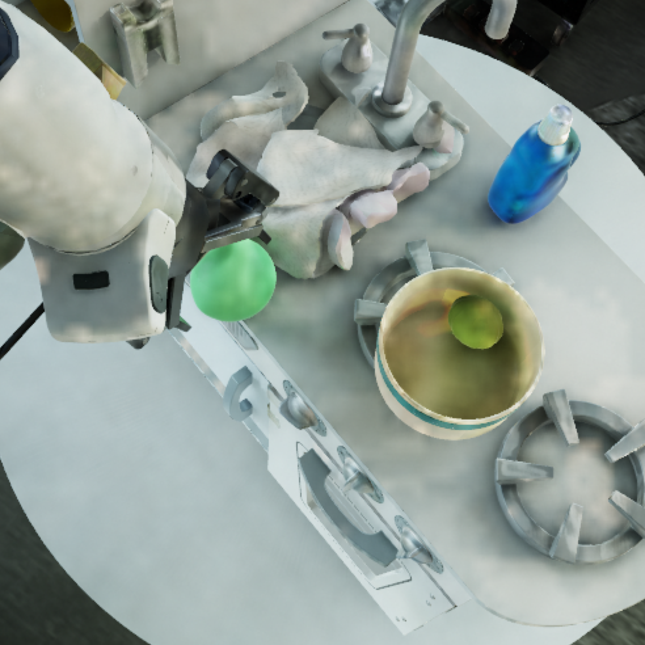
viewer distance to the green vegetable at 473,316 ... 69.8 cm.
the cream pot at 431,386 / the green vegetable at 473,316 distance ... 6.4 cm.
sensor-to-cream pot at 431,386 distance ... 71.4 cm.
